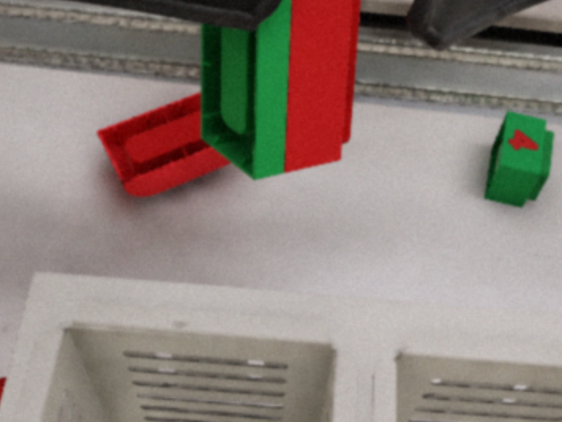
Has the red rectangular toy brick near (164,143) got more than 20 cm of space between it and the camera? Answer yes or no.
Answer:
yes
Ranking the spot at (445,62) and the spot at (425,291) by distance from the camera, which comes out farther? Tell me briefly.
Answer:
the spot at (445,62)
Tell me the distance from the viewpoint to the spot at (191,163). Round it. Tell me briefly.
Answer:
41 cm, roughly.
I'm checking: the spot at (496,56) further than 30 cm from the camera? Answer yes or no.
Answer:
yes
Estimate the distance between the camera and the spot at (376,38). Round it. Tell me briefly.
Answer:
50 cm from the camera.
